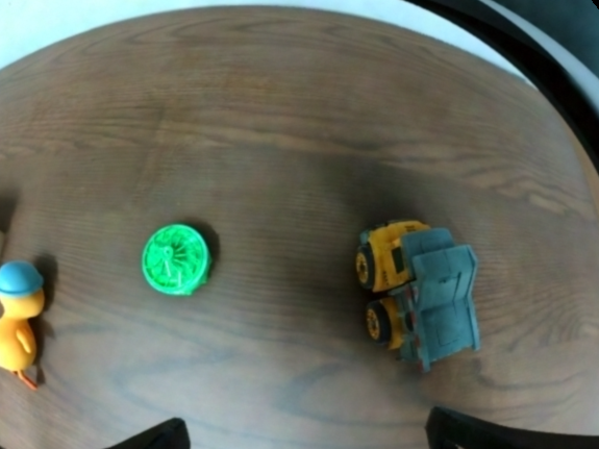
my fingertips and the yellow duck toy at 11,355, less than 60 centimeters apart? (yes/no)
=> Yes
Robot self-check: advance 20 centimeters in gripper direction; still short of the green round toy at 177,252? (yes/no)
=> No
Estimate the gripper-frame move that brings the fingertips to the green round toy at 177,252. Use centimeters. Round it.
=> It's 8 centimeters to the left, 5 centimeters up and 11 centimeters forward in the gripper's frame.
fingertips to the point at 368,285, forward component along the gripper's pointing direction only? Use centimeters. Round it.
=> Approximately 11 centimeters.
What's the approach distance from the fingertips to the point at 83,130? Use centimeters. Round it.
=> Still 19 centimeters.
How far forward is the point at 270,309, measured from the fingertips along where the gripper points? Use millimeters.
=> Estimated 121 millimeters.
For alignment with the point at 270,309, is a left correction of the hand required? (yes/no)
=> Yes
